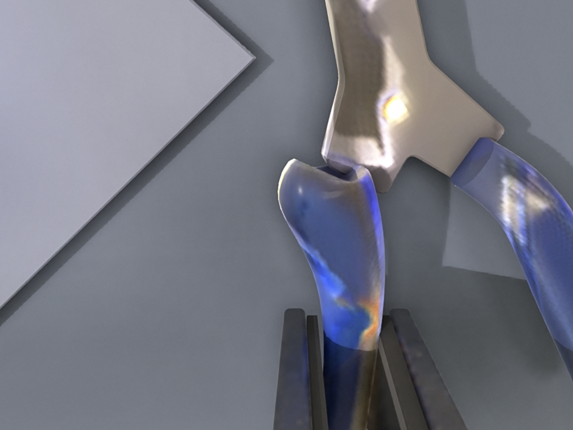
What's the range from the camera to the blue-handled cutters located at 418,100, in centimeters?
6.7 centimeters

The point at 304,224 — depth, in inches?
2.6 inches

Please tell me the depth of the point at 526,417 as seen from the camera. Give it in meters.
0.140 meters

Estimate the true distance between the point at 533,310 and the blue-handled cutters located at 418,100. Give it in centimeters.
8.5 centimeters

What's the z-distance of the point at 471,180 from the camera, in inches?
2.7 inches

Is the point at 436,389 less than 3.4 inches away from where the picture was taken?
Yep

